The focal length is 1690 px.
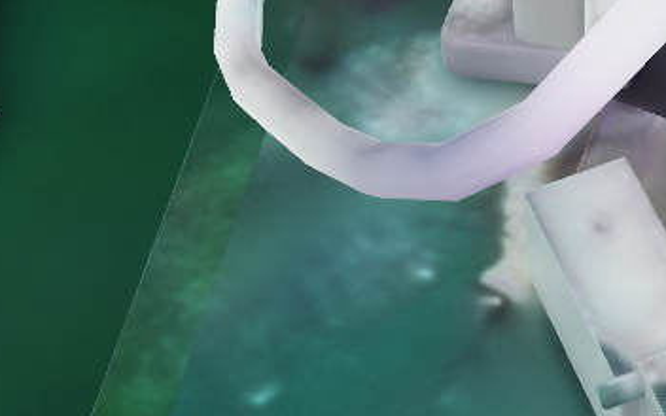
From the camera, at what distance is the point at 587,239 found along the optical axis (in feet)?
2.504

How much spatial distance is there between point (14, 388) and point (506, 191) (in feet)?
0.886

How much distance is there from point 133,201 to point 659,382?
1.093 feet

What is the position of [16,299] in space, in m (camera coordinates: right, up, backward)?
(-0.164, -0.048, -0.885)

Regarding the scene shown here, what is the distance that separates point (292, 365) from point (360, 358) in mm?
34

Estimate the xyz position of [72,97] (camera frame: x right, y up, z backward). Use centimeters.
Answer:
(-14.6, 6.2, -96.6)

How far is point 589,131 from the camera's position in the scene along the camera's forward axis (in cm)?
90.0

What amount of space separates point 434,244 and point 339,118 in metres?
0.103

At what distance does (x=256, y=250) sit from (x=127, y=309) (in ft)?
0.237

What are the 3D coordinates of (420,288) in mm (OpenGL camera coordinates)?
(44, -41, -853)

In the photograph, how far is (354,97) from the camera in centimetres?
93.5

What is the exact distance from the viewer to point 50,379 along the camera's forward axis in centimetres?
85.2

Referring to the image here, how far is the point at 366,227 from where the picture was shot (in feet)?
2.888

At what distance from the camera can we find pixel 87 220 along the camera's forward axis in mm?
911

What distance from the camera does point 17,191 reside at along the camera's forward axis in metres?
0.929

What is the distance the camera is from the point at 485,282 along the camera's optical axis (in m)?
0.850

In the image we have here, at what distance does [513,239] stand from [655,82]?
0.129 metres

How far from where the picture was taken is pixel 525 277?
84.8 cm
